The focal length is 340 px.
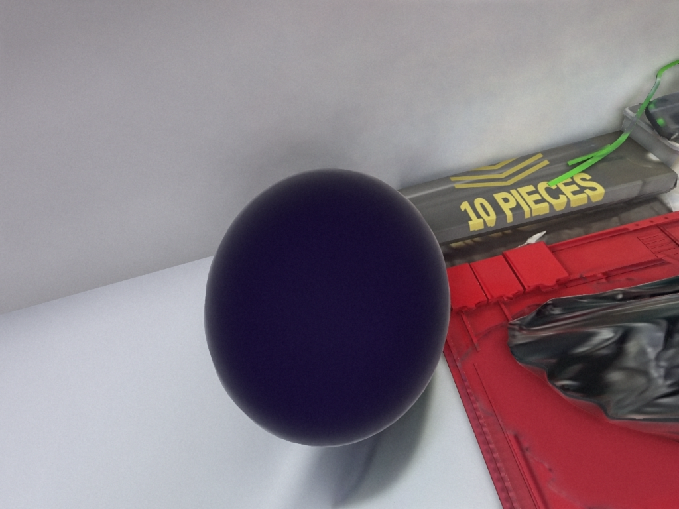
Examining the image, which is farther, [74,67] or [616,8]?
[616,8]

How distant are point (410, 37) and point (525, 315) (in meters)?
0.322

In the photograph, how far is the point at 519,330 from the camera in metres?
0.331

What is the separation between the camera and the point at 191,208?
46.4 centimetres

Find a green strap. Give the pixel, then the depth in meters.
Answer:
(605,151), 0.438 meters

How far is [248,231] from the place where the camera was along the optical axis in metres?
0.273

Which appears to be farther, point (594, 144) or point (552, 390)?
point (594, 144)

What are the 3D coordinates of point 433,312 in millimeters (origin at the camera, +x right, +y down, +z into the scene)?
(72, 45, 259)

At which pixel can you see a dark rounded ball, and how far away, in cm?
(306,257), 24.0 cm

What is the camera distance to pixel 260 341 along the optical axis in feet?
0.762

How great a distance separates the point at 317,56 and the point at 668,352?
1.288 feet

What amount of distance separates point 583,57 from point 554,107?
5.9cm

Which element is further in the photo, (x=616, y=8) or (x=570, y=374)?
(x=616, y=8)

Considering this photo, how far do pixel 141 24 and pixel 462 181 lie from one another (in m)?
0.410

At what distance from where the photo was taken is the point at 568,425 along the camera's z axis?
0.301 metres

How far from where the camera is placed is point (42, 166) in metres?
0.386

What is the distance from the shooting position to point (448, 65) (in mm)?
376

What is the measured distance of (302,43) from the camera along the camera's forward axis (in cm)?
33.6

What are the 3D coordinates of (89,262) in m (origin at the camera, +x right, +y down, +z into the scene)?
(-0.379, 0.012, 0.507)
